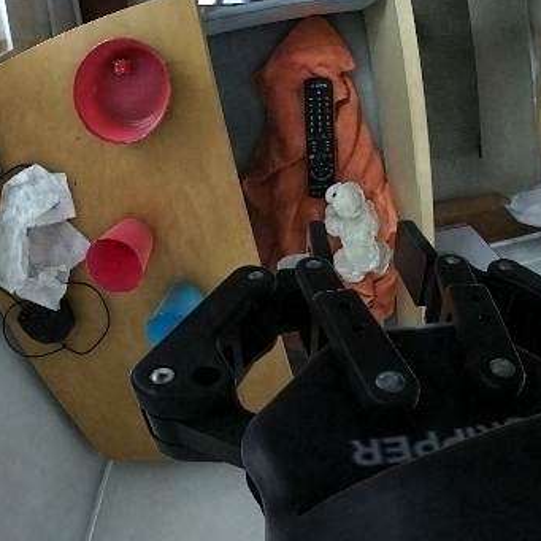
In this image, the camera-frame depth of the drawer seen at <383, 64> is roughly 0.534 m.
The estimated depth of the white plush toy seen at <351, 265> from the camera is 0.663 m.
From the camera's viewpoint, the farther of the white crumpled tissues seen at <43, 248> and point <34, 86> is the white crumpled tissues seen at <43, 248>.
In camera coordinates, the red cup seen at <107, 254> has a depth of 0.484 m.
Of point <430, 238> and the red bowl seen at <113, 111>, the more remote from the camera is point <430, 238>.
